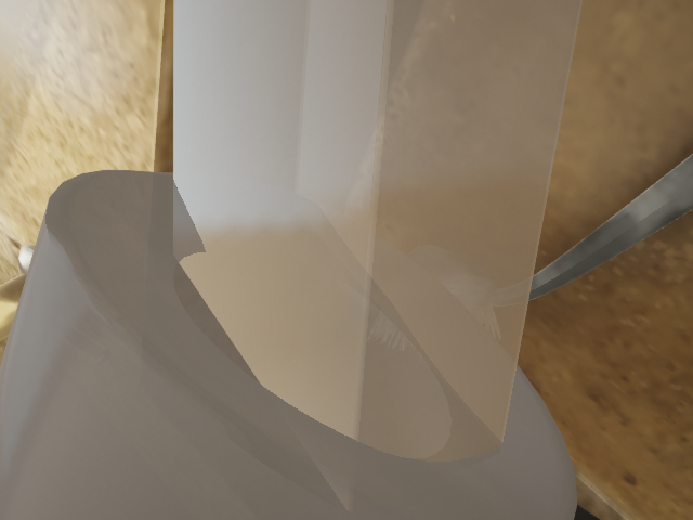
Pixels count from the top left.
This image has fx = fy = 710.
> The grey dish brush sideways from the fingers: how far? Use a full sentence.
Laterally, the grey dish brush lies away from the gripper tips by 5.6 inches to the right.
> From the fingertips, how far forward (along the gripper axis) is the grey dish brush? Use a full sentence.
In the gripper's forward direction, the gap from the tips to the grey dish brush measures 5.6 inches.
